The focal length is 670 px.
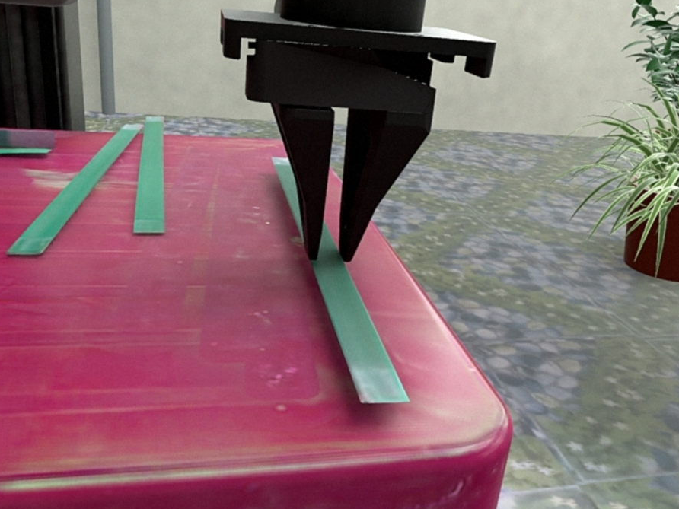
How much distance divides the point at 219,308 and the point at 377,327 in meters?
0.06

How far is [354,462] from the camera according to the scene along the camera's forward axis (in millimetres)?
191

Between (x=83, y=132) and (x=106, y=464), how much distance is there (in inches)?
16.42

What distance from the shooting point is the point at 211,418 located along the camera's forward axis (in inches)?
7.97

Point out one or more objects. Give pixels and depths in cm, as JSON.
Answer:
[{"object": "green strip", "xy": [354, 322], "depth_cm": 24.8}]

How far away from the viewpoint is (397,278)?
0.32 meters

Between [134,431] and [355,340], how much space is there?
0.265 ft

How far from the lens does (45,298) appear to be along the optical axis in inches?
10.46

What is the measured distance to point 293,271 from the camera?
313mm

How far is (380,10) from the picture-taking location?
0.24m

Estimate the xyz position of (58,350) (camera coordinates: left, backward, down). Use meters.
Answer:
(0.097, -0.231, 0.033)

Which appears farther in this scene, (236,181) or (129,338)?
(236,181)

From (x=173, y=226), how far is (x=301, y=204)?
89 mm

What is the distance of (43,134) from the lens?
479 millimetres

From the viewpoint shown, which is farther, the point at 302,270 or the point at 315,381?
the point at 302,270

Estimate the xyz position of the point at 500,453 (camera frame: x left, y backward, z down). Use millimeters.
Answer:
(-50, -206, 61)

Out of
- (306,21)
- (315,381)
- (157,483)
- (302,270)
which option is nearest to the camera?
(157,483)

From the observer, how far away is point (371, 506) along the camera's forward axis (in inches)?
7.68
